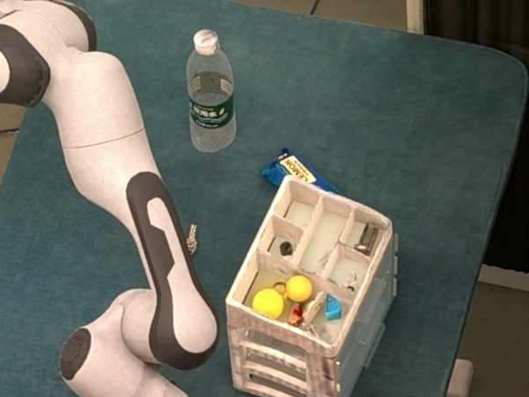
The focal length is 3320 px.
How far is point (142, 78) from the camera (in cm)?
485.2
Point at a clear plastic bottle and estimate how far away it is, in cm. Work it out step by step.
Location: (209, 103)
Edge pixels: (188, 100), (233, 97)
Apparent size = sqrt((233 - 188)**2 + (100 - 97)**2) = 45 px
Real size ~ 6.4 cm
Distance = focal length * real size / apparent size = 3320 * 6.4 / 45 = 472.2 cm
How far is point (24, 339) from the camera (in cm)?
467.2
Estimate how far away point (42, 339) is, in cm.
466.7
